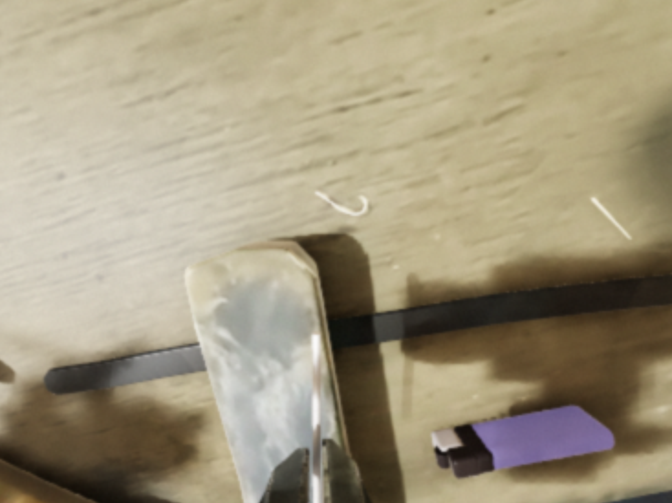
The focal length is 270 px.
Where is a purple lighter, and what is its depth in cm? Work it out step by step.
Location: (473, 443)
Edges: (436, 457), (600, 424)
Size in the image = √((600 − 436)² + (457 − 424)²) = 167 px
Actual size ≈ 8.1 cm
Depth = focal length × actual size / size in the image = 270 × 8.1 / 167 = 13.1 cm
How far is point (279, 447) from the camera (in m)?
0.11
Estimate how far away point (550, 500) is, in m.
0.16
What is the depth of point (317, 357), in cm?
7.8
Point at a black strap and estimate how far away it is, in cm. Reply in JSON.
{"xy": [658, 289], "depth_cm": 13.6}
